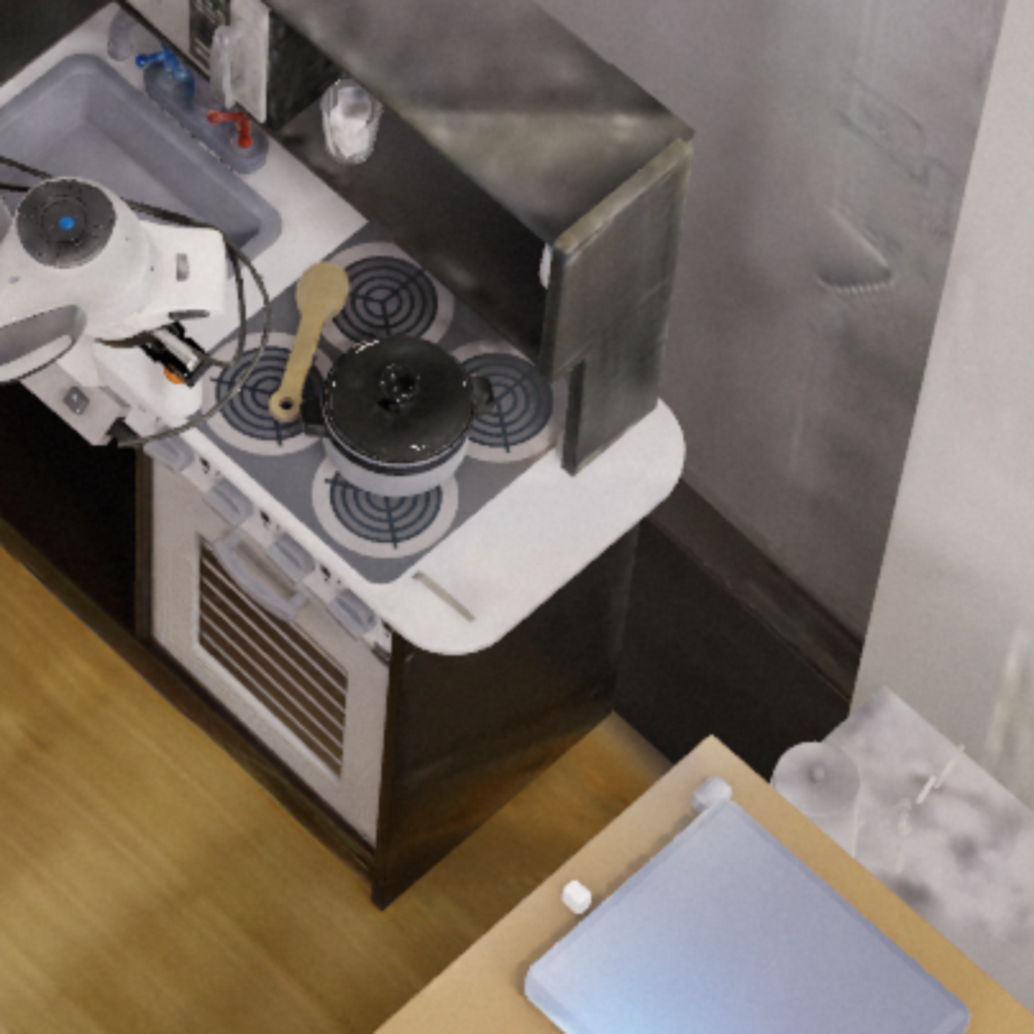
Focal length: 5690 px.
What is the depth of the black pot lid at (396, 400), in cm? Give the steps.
Real size ≈ 12.2 cm
Opposite edges: (322, 400), (475, 400)
Size in the image = 475 − 322 = 153 px
Depth = focal length × real size / size in the image = 5690 × 12.2 / 153 = 453.7 cm
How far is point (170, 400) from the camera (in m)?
4.602
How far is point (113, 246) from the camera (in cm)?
409.3
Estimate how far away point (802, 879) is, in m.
3.813
